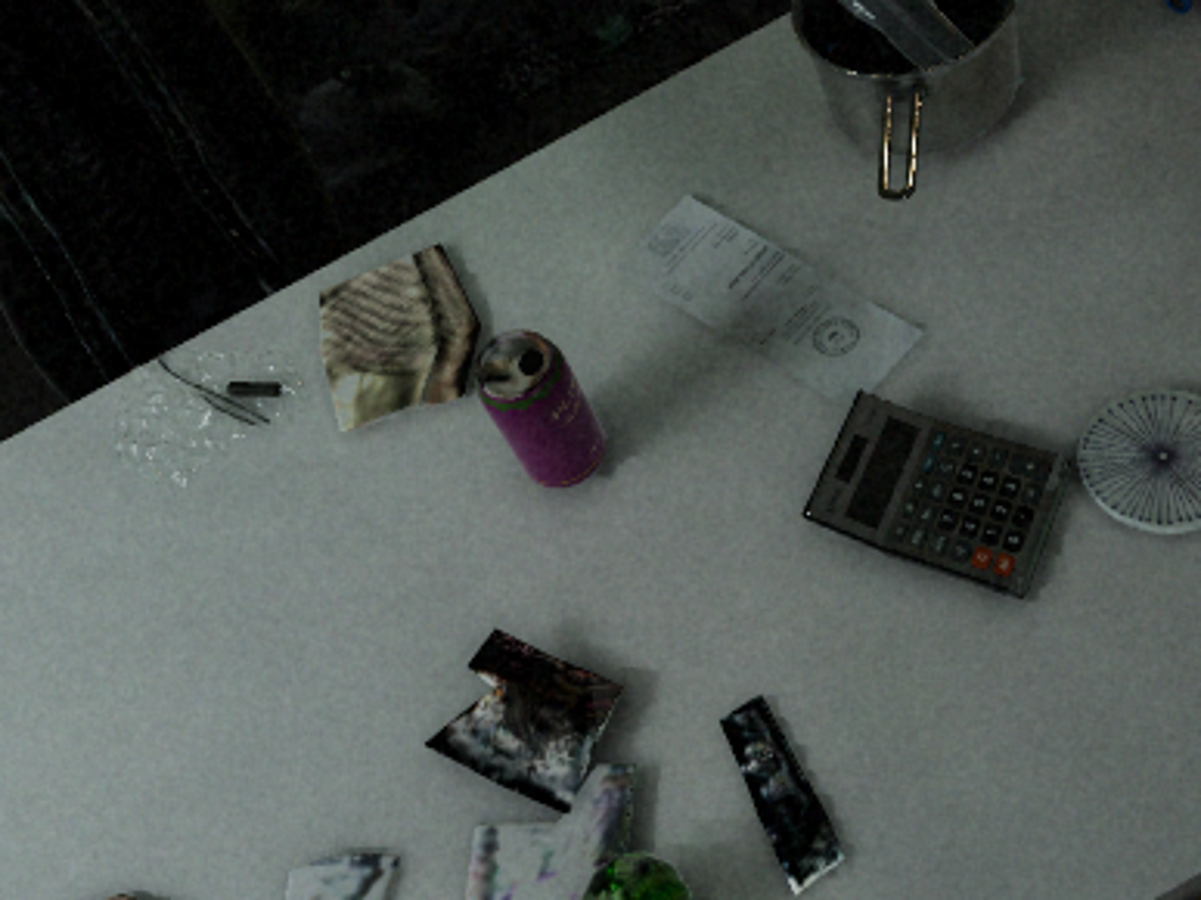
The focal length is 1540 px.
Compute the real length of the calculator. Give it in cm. 14.5 cm
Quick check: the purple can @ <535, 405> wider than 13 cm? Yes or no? no
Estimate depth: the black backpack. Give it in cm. 145.2 cm
